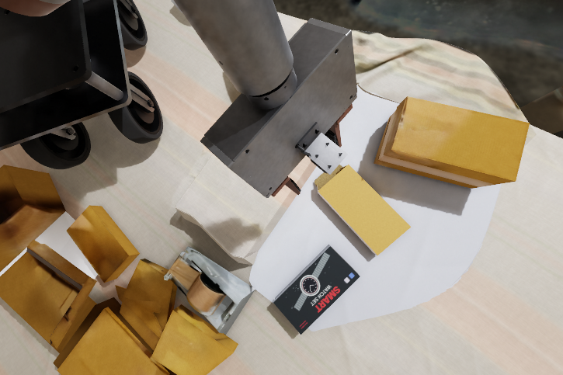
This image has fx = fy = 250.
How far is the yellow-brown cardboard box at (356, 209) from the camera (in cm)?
60.5
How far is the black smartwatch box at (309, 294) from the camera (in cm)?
58.0
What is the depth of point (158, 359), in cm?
60.5
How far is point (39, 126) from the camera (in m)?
0.49
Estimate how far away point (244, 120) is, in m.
0.20
